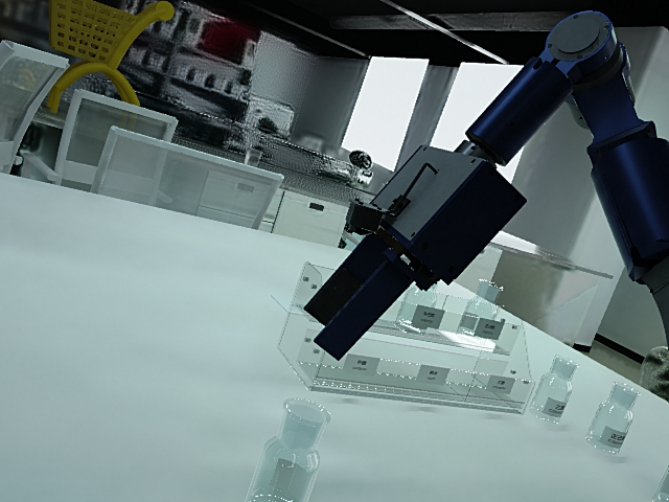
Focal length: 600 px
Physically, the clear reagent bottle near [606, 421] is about 9.5cm in length.
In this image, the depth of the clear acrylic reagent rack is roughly 77.7cm.
